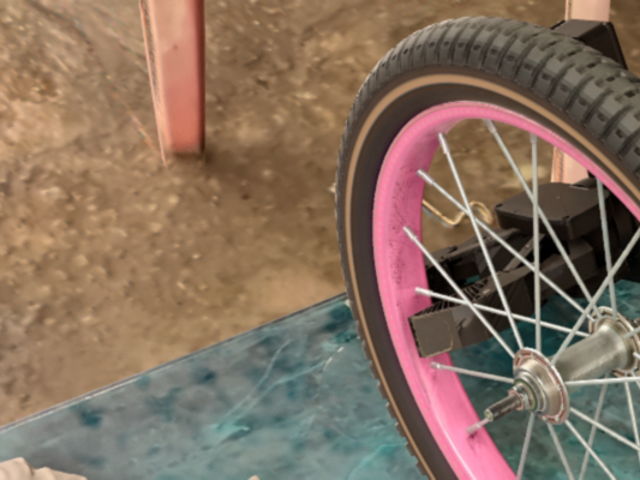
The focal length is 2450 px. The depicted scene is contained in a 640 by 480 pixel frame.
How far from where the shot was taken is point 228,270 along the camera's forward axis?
9.694 ft

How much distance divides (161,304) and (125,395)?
1271mm

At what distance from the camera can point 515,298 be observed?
1.445 m

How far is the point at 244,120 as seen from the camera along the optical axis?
10.577 ft

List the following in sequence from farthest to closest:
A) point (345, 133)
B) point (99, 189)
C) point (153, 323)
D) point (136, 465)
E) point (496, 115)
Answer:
point (99, 189) > point (153, 323) > point (136, 465) > point (345, 133) > point (496, 115)

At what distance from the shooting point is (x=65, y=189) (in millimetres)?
3085

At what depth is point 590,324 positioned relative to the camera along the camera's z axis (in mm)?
1350

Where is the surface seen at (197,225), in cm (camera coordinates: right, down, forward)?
(-15.1, -1.9, 303.1)

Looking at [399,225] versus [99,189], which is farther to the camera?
[99,189]

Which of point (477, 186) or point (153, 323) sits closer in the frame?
point (153, 323)

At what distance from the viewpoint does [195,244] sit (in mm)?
2998

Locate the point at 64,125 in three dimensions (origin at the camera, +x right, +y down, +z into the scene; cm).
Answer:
(-33.4, -15.0, 320.1)

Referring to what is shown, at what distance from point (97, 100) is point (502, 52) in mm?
2061

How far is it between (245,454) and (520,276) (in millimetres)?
247

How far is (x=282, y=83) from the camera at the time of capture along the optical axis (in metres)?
3.301

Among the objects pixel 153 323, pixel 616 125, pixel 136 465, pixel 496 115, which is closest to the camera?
pixel 616 125

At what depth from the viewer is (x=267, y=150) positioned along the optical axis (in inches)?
124.73

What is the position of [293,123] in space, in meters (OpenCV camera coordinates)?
(-0.035, -0.154, 3.223)

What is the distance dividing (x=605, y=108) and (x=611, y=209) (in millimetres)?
326

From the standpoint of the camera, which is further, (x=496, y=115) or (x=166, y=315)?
(x=166, y=315)

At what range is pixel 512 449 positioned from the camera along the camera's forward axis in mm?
1597

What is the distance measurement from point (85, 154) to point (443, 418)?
1750mm

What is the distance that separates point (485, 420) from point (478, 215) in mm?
1627
